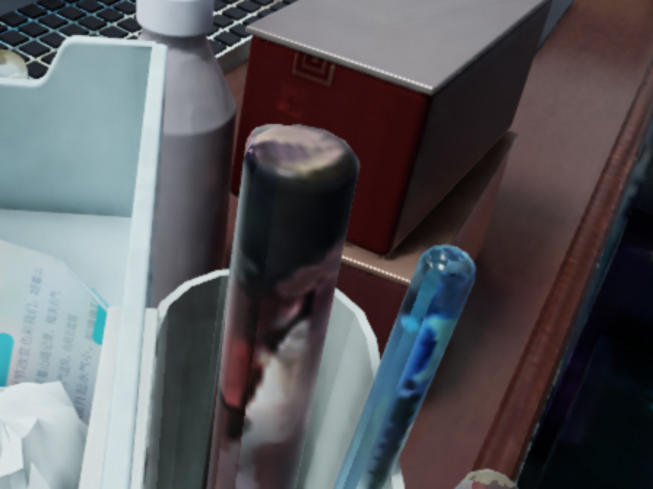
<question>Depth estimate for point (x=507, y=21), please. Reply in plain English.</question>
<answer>The depth at point (x=507, y=21) is 0.397 m.</answer>
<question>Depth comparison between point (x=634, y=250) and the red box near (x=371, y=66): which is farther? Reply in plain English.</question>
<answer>Of point (x=634, y=250) and the red box near (x=371, y=66), the one with the larger depth is point (x=634, y=250).</answer>
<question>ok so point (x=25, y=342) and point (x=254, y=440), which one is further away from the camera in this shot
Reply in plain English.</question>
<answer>Of point (x=25, y=342) and point (x=254, y=440), the camera is farther from point (x=25, y=342).</answer>
